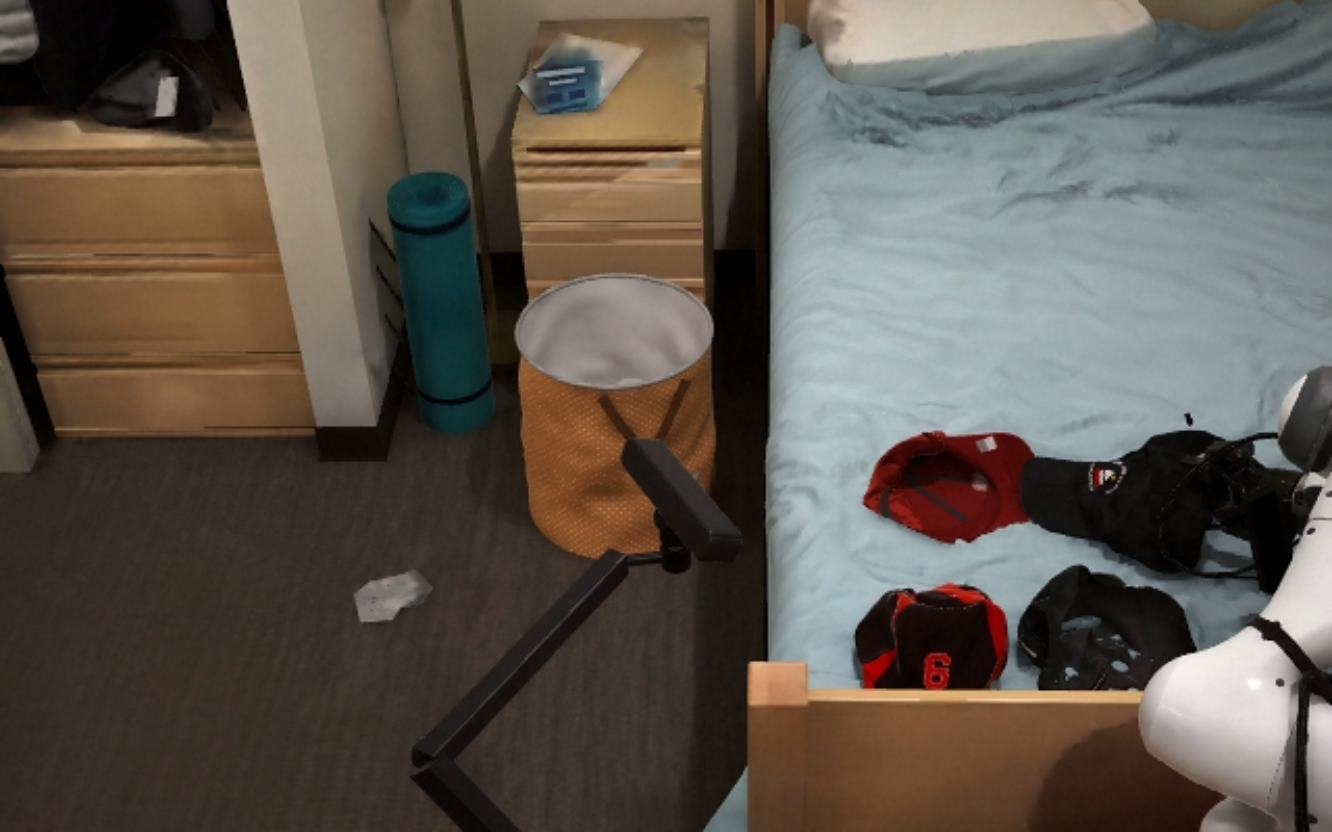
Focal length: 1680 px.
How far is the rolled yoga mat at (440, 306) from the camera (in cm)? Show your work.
True span ≈ 59.1 cm
Edges: (424, 172), (456, 432)
Span in the image = √((456 − 424)² + (432 − 172)²) = 262 px
Distance = focal length × true span ÷ span in the image = 1680 × 59.1 ÷ 262 = 379.0 cm
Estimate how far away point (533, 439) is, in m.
3.333
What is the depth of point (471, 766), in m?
2.993
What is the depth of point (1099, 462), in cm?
228.7
